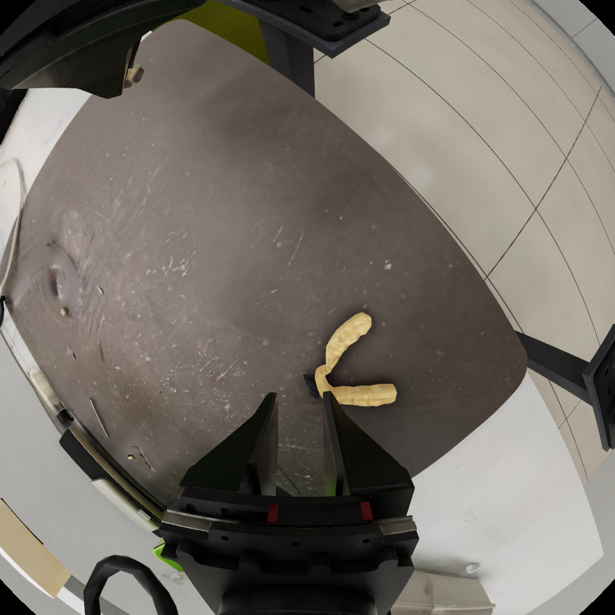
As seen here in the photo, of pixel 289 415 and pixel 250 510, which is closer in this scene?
pixel 250 510

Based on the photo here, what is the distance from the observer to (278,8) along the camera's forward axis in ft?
0.478

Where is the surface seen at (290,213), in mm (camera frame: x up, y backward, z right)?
(64, -185, -11)

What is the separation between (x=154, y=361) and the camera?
0.681 ft

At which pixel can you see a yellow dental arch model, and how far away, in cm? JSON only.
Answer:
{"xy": [348, 338], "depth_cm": 18.5}

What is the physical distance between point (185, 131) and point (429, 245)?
20.4 cm

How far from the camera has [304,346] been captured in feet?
0.654

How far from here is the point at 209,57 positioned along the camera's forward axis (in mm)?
164

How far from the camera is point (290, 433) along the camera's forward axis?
21.2cm

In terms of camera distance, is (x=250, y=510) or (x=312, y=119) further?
(x=312, y=119)

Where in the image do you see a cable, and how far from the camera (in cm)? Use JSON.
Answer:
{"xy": [3, 280], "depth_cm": 19.2}

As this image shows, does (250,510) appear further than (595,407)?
No

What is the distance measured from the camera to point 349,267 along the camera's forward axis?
18.9 centimetres

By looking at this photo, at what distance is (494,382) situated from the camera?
0.198 metres

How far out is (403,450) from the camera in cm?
21.1

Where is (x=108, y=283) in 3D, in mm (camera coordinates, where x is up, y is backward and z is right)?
(20, -199, -169)

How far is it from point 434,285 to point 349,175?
0.098 metres

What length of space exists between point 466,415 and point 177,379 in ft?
0.803

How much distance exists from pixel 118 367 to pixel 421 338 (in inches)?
10.08

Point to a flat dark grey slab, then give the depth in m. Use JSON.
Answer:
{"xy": [139, 507], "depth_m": 0.219}
